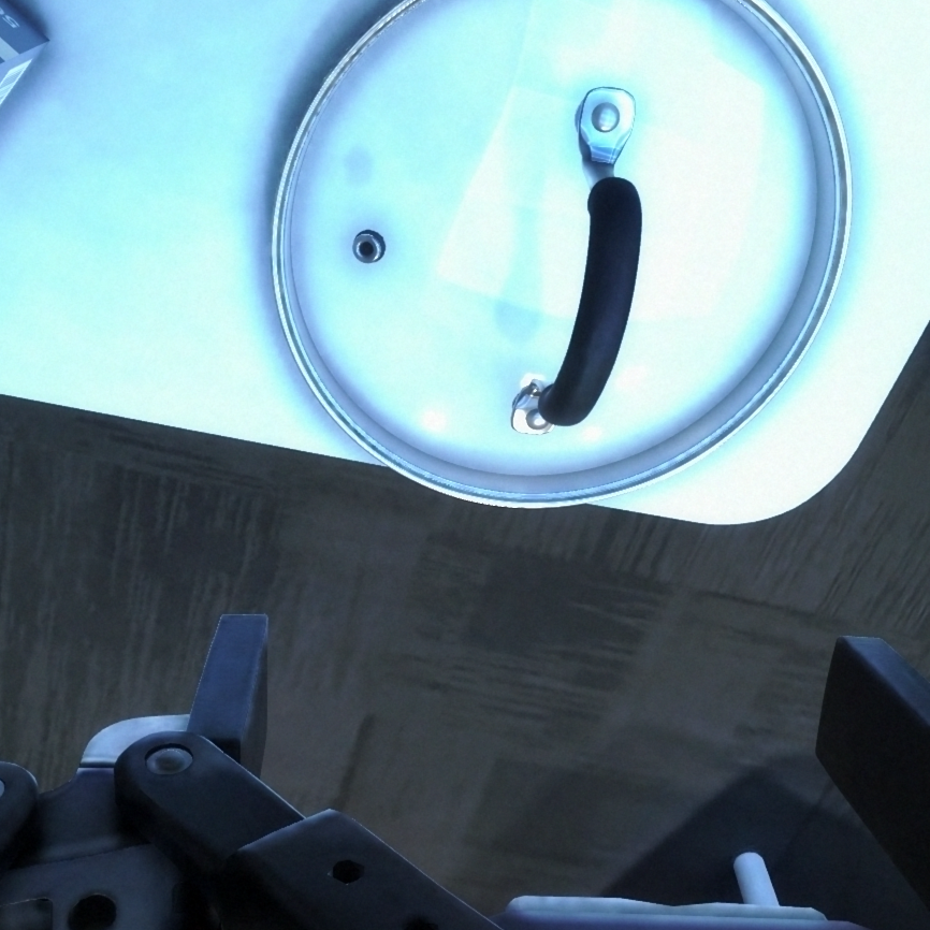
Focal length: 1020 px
Aligning the fingers with the clear glass pot lid at (562, 318), as seen in the wrist camera, takes a vertical move of three centimetres up.
Between the surface at (31, 337) and the surface at (596, 346), my fingertips are closest to the surface at (596, 346).
Measured left/right from the fingertips, the clear glass pot lid at (562, 318) sits three centimetres right.
The approach-axis offset between the TCP and the clear glass pot lid at (562, 318) is thirteen centimetres.
